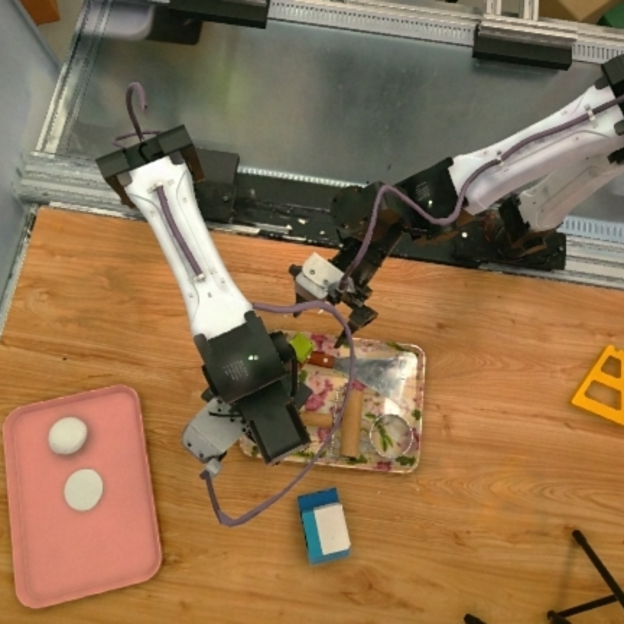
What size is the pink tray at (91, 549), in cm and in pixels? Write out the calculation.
Real size ≈ 31.0 cm
Edges: (63, 397), (92, 594)
Size in pixels = √((92 - 63)² + (594 - 397)²) = 199 px
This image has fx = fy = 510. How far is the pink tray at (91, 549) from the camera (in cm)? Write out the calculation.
Distance = focal length × real size / size in pixels = 510 × 31.0 / 199 = 79.4 cm
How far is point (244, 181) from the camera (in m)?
0.969
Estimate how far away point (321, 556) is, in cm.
78.6
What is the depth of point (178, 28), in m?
1.047
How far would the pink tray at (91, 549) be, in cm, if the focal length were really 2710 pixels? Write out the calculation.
Distance = focal length × real size / size in pixels = 2710 × 31.0 / 199 = 422.2 cm
